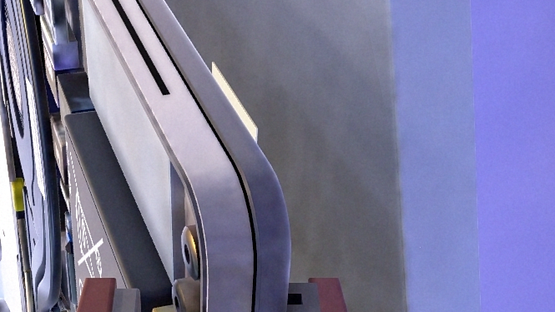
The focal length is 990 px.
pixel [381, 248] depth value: 197 mm
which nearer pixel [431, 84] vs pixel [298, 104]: pixel [431, 84]
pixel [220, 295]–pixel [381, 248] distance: 93 mm
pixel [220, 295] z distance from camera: 108 mm
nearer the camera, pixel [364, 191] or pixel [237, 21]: pixel [364, 191]
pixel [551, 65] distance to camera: 922 mm
